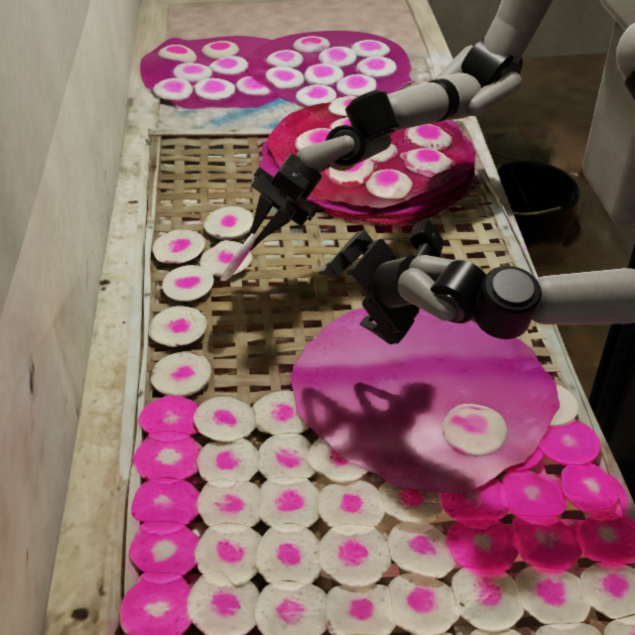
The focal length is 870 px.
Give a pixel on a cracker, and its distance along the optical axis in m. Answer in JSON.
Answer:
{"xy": [378, 47], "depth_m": 1.943}

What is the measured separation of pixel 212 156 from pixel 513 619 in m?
1.05

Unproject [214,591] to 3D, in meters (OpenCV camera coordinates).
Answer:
(-0.113, 0.303, 0.957)

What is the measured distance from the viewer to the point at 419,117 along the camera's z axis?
1286 mm

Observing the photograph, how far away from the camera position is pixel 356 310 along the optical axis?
1.30 meters

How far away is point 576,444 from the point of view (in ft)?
3.62

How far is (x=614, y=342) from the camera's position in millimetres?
1654

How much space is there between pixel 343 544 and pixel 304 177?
20.03 inches

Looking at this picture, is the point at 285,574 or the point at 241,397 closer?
the point at 285,574

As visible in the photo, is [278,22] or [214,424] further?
[278,22]

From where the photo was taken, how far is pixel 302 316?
4.255ft

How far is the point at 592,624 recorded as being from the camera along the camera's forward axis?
94.2 centimetres

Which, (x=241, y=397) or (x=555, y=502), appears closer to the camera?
(x=555, y=502)

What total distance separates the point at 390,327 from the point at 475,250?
1.308ft

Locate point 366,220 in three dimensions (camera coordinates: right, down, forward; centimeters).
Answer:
(8.3, -16.4, 146.7)

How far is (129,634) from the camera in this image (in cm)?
91.6

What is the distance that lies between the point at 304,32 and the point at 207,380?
1.17 m

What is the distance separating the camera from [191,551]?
99.5cm
